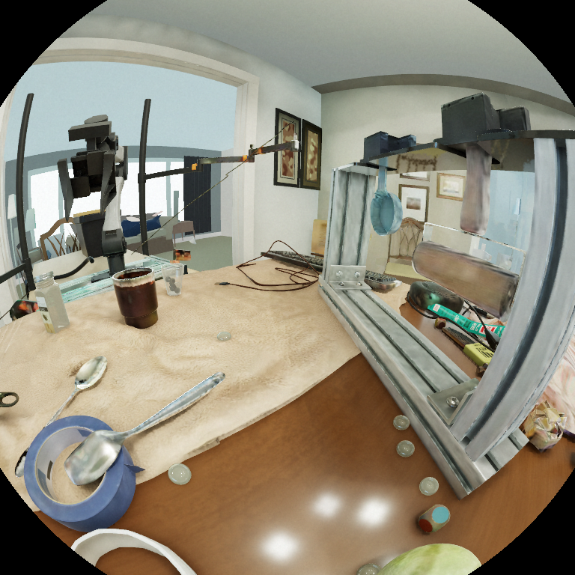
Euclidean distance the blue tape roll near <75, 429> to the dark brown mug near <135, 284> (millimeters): 222
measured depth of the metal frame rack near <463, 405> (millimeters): 129
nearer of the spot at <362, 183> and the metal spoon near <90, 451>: metal spoon near <90, 451>
